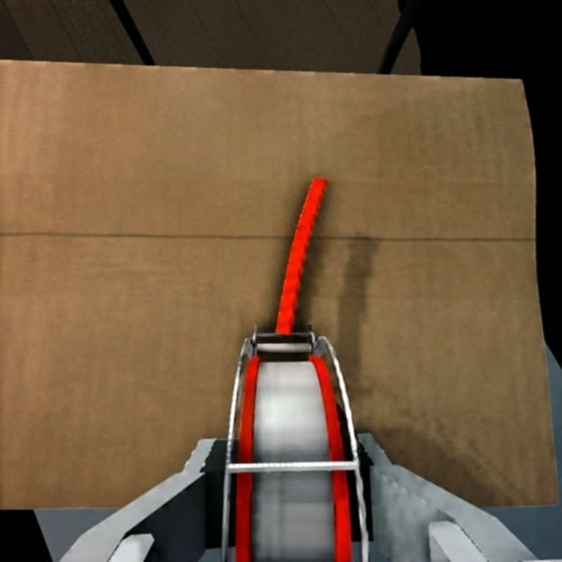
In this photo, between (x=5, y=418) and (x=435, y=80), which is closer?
(x=5, y=418)

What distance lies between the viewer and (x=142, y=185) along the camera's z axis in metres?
0.117

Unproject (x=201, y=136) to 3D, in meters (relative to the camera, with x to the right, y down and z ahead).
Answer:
(-0.041, -0.075, 0.120)

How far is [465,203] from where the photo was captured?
0.396ft

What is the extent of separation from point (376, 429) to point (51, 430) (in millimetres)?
148

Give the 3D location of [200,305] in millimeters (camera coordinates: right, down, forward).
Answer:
(-39, 12, 113)

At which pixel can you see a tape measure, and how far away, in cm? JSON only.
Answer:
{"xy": [302, 412], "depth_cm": 5.3}

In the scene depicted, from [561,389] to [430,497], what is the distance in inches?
12.78

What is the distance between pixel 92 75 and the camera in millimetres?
122

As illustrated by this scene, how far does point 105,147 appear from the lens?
11.8 cm

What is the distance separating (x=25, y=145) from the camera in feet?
0.385

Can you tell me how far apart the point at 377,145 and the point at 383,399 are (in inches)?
5.03

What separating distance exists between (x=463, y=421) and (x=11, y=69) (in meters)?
0.286

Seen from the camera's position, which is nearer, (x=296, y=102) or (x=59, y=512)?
(x=296, y=102)

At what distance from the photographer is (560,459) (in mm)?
232

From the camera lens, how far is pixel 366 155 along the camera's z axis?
122 millimetres

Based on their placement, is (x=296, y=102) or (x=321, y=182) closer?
(x=321, y=182)

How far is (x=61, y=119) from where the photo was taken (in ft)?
0.391
